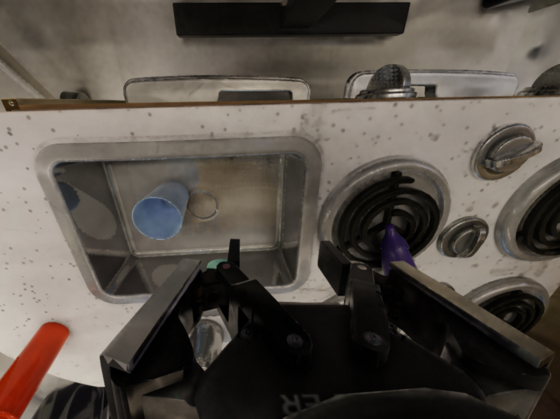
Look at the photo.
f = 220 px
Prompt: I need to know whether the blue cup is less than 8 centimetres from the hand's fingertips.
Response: no

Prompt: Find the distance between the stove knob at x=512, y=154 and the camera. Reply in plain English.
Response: Estimated at 19.6 centimetres.

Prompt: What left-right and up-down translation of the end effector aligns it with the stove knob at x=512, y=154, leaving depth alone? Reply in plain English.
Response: That's 21.2 centimetres to the right and 6.6 centimetres up.

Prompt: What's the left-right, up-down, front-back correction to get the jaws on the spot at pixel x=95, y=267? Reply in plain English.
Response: That's 18.9 centimetres to the left, 5.5 centimetres down and 6.6 centimetres forward.

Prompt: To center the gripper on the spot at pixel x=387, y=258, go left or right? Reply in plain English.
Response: Right, I think.

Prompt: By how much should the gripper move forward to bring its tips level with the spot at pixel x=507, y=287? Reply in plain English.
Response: It's 7.3 centimetres.

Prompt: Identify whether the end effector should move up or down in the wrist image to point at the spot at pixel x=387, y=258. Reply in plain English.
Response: It has to go down to point at the spot at pixel x=387, y=258.

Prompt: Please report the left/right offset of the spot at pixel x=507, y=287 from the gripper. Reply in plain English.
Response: Something like 30.6 centimetres to the right.

